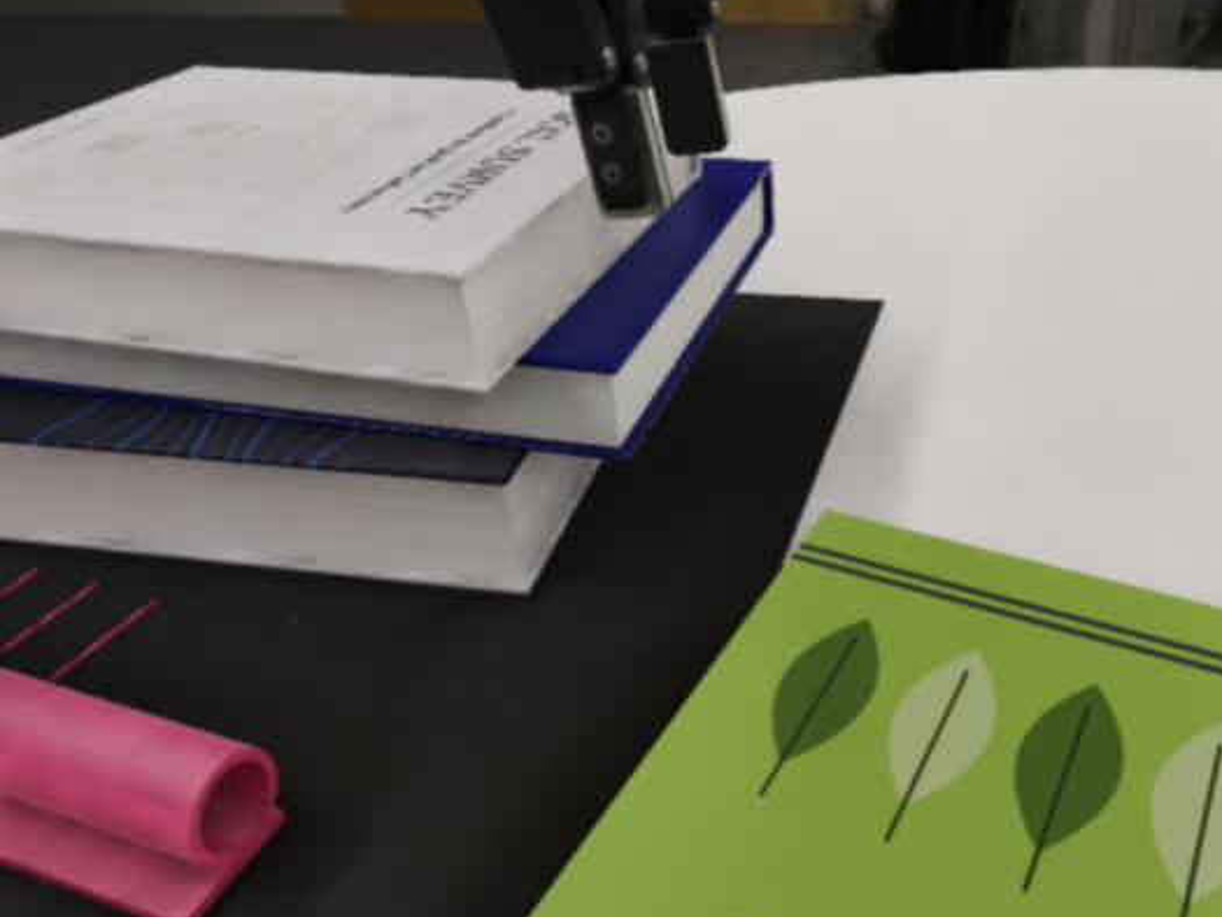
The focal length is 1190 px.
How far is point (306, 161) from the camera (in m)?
0.401
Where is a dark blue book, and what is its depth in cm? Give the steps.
Pixel: (87, 464)
Endpoints: (283, 570), (301, 423)
Span in pixels = √((301 - 283)² + (570 - 423)²) = 148 px
Real span ≈ 5.1 cm
Depth = focal length × real span / span in pixels = 1190 × 5.1 / 148 = 41.0 cm
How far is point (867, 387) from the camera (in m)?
0.492
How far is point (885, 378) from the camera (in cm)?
49.8
